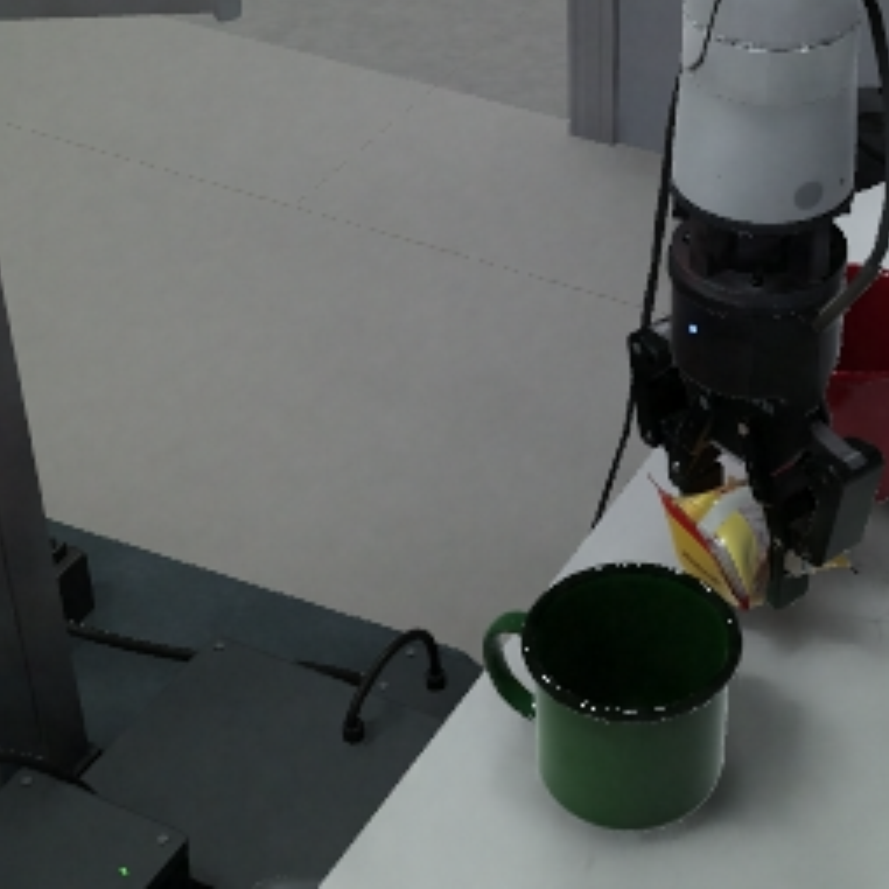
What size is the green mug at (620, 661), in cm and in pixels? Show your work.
Physical size ~ 10.9 cm
Edge pixels: (575, 574), (696, 808)
Size in the image = sqrt((696 - 575)**2 + (808 - 574)**2) = 263 px
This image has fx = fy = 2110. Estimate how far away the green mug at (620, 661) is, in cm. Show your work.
Depth = focal length * physical size / size in the image = 2110 * 10.9 / 263 = 87.4 cm
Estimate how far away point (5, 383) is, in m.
1.264
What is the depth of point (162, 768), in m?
1.388
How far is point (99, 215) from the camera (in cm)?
230.9
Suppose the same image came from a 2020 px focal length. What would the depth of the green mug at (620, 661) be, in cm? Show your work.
Depth = focal length * physical size / size in the image = 2020 * 10.9 / 263 = 83.7 cm
